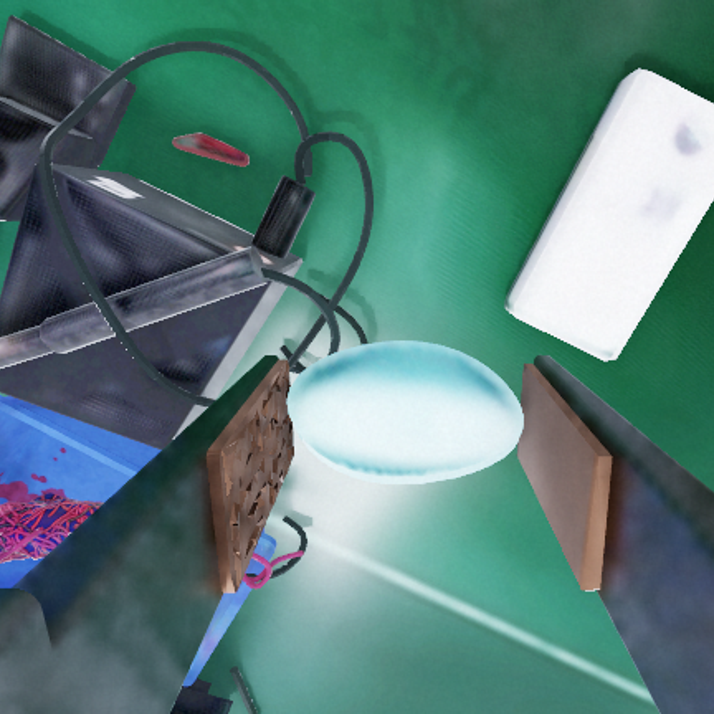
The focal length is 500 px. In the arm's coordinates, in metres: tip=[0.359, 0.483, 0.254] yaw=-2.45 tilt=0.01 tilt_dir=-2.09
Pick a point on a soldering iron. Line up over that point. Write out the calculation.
Soldering iron: at (195, 285)
Going straight down, the gripper lands at: (399, 283)
Gap right in the image: about -0.093 m
Gap up in the image: about 0.013 m
Image right, in the arm's axes = (cos(yaw), sin(yaw)) = (cos(-2.45), sin(-2.45)) = (-0.770, -0.638)
Image up, in the arm's axes = (-sin(yaw), cos(yaw)) = (0.638, -0.770)
Move = gap right * image right + gap up * image up = -0.093 * (-0.770, -0.638) + 0.013 * (0.638, -0.770) = (0.080, 0.049) m
Target = tip + move = (0.359, 0.483) + (0.080, 0.049) = (0.439, 0.532) m
Distance to move = sqrt(0.080^2 + 0.049^2) = 0.094 m
Already lined up (within 0.02 m)? 0.094 >= 0.02, so no
